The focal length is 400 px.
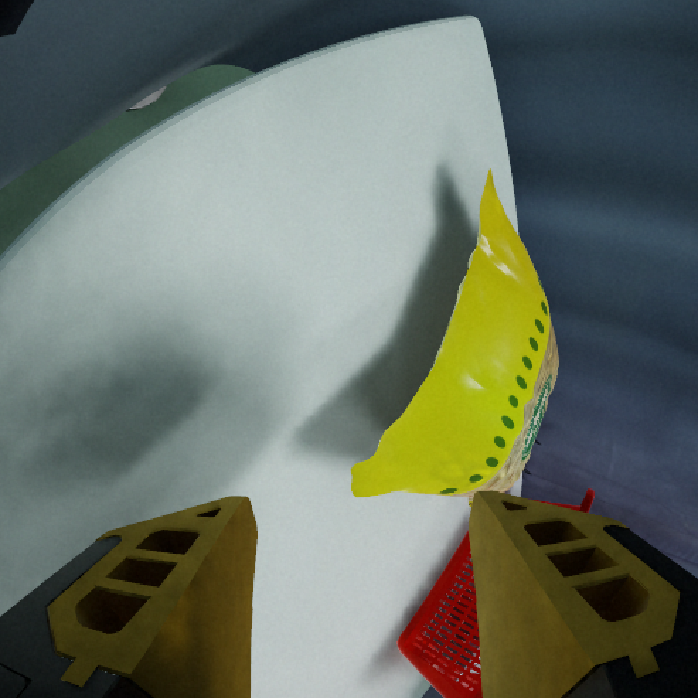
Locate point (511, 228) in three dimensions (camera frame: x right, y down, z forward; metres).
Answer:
(0.073, -0.056, 0.164)

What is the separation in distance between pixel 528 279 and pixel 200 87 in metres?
0.875

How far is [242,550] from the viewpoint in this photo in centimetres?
8.0

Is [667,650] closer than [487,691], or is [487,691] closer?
[667,650]

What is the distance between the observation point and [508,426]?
17.4 cm

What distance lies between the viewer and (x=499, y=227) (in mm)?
158

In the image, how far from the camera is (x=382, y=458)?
0.424 feet

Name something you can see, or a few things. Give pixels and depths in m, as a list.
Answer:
- red plastic basket (462, 691): 0.234 m

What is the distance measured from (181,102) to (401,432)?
878mm

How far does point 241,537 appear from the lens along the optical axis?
0.264 ft

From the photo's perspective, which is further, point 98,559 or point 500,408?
point 500,408

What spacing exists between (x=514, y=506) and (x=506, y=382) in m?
0.102

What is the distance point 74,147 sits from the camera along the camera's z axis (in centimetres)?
56.2

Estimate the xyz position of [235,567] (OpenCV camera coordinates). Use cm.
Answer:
(-2.5, 4.6, 7.4)

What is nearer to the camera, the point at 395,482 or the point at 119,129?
the point at 395,482

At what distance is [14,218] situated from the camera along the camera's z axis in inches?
20.28

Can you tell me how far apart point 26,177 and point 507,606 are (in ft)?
2.788

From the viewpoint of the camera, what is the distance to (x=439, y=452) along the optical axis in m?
0.154
